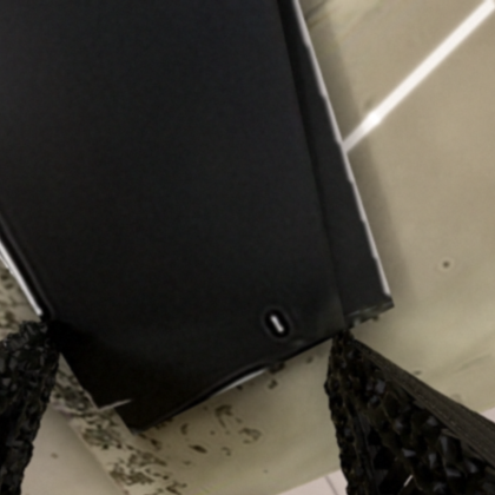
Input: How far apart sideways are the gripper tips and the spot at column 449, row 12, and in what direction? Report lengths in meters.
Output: right by 0.059 meters
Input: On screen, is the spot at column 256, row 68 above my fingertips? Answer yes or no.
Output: yes
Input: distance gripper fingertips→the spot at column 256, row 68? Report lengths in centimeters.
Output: roughly 7.0 centimeters
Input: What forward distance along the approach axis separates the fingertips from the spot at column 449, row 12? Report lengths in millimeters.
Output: roughly 26 millimeters
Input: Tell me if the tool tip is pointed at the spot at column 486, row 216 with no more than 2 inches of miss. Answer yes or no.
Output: no
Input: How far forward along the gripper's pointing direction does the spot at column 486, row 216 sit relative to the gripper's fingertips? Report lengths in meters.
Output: roughly 0.016 meters
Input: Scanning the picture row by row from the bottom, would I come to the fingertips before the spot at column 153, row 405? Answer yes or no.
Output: no
